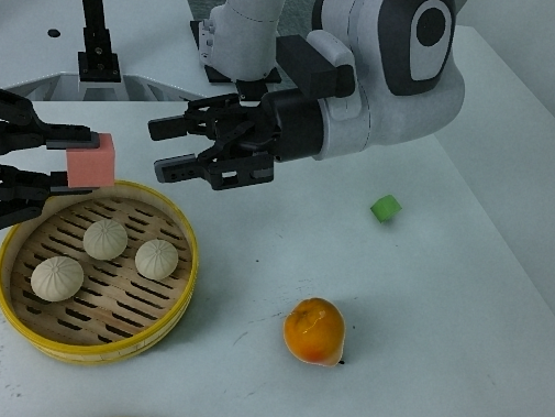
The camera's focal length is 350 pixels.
<question>Camera distance of the salmon pink block at (99, 162) in centimetres?</question>
<answer>From the lens, the salmon pink block at (99, 162) is about 29.2 cm away.</answer>
<question>Which one is more in the foreground, the white bun at (53, 278) or pixel (341, 399)?</question>
<answer>From the camera's viewpoint, the closer of the white bun at (53, 278) and pixel (341, 399) is the white bun at (53, 278).</answer>
<question>What's the as-the-crow-flies distance from the yellow rimmed bamboo steamer basket at (144, 198) to the salmon pink block at (99, 162) in centimetres?</question>
<answer>The estimated distance from the salmon pink block at (99, 162) to the yellow rimmed bamboo steamer basket at (144, 198) is 21.9 cm.</answer>
<question>need distance the white bun at (53, 278) to the green block at (380, 206)
Use centimetres.</question>
<answer>The Euclidean distance from the white bun at (53, 278) to the green block at (380, 206) measures 51.2 cm.</answer>
